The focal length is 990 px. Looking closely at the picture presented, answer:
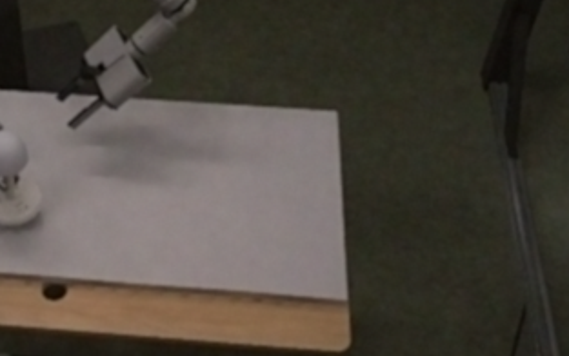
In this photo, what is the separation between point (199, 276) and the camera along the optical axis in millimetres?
1884

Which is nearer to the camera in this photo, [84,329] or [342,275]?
[84,329]

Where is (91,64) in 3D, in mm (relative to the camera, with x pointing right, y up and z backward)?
(-387, 231, -1979)

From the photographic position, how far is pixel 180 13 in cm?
191.5

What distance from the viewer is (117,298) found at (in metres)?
1.854

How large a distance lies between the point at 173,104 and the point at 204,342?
0.600 metres

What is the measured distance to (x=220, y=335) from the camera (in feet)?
6.000

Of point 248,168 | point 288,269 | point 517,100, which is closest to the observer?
point 288,269

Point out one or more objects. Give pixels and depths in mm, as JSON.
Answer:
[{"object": "white table lamp", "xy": [2, 151], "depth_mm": 1761}]

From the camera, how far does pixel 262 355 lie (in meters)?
2.129

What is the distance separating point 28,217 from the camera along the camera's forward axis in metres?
1.881

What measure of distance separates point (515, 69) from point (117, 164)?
4.579 feet

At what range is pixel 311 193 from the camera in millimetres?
2056

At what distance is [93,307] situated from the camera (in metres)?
1.834

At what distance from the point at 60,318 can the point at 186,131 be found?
1.736ft

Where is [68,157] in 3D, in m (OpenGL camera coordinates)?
(-0.452, 0.044, -2.050)

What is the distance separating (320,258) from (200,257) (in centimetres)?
23.1
